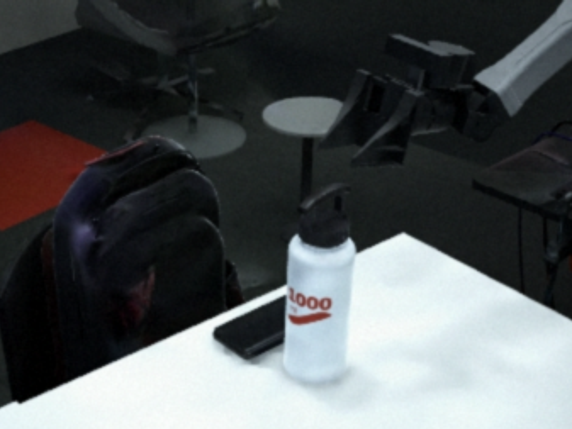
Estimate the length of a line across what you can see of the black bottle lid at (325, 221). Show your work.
Real size ≈ 7.9 cm
Opposite edges: (325, 186), (325, 247)
Size in the image = 247 − 186 = 61 px
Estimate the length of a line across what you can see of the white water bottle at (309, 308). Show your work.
Real size ≈ 8.7 cm
Opposite edges: (287, 307), (351, 312)
Size in the image = √((351 − 287)² + (312 − 307)²) = 64 px
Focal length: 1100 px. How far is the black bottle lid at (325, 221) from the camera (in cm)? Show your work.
Depth = focal length × real size / size in the image = 1100 × 7.9 / 61 = 142.5 cm
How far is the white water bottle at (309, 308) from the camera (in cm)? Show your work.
Depth = focal length × real size / size in the image = 1100 × 8.7 / 64 = 149.5 cm
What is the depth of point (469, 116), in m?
1.508
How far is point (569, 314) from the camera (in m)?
2.982
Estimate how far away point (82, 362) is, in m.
1.777
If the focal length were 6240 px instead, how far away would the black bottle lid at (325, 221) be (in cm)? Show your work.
Depth = focal length × real size / size in the image = 6240 × 7.9 / 61 = 808.1 cm
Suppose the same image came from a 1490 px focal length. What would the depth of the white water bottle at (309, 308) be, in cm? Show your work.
Depth = focal length × real size / size in the image = 1490 × 8.7 / 64 = 202.5 cm
